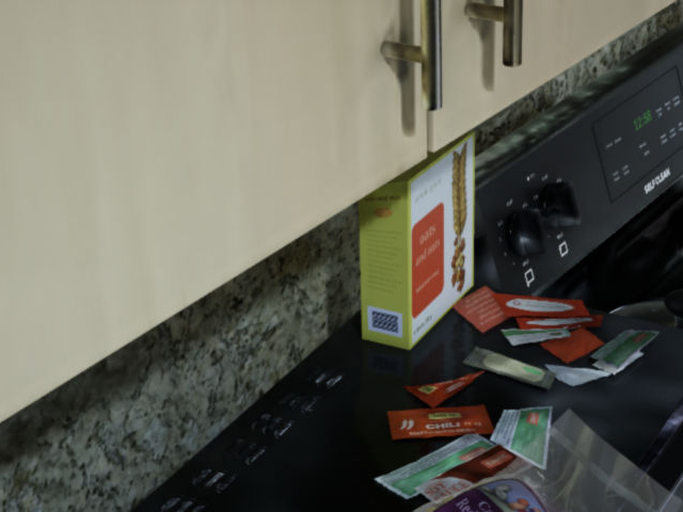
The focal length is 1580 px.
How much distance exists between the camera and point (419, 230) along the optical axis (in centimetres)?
129.9

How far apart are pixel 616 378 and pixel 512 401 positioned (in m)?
0.092

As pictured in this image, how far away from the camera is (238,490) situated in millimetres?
1148

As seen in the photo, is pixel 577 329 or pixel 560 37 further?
pixel 577 329

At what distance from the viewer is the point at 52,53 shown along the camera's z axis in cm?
67.2

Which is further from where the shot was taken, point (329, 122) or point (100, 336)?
point (329, 122)

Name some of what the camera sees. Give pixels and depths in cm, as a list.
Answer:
- sachet [448,459]: 117.1 cm

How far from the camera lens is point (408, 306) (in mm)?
1309

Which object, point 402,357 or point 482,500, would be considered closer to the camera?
point 482,500

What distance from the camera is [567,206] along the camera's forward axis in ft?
5.235

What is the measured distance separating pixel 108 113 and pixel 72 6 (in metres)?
0.056

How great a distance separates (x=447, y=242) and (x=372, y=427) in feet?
0.689

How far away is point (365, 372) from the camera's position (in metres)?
1.295

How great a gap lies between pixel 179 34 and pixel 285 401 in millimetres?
566

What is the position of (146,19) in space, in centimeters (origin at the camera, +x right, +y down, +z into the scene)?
(-8.9, -10.7, 71.6)

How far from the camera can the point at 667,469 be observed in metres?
1.156

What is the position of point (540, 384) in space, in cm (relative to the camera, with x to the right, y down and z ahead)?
(15.8, 10.2, 125.6)

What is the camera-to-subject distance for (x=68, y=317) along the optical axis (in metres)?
0.719
